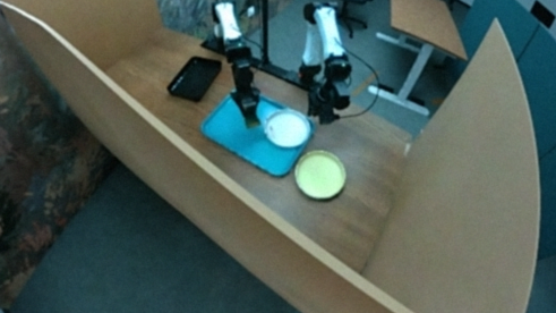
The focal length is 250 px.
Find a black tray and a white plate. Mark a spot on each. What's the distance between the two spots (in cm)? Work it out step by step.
Black tray: at (191, 84), depth ≈ 119.9 cm
White plate: at (284, 134), depth ≈ 101.4 cm
Gap across the image ≈ 48.7 cm
Depth gap = 119.9 - 101.4 = 18.5 cm
Distance = √(gap across the image² + depth gap²) = √(48.7² + 18.5²) = 52.1 cm
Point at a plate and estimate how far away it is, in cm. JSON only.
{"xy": [321, 172], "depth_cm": 90.8}
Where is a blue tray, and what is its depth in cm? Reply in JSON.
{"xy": [266, 158], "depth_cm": 96.5}
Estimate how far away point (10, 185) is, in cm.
102.6
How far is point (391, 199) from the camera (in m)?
0.839
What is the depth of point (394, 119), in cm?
192.2
